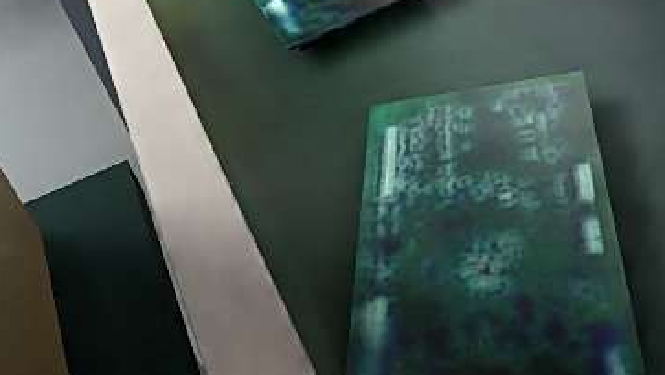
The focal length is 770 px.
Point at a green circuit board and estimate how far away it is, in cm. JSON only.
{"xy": [456, 320], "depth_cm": 27.9}
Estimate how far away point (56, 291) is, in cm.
39.3
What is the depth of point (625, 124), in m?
0.34
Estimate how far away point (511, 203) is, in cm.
31.0
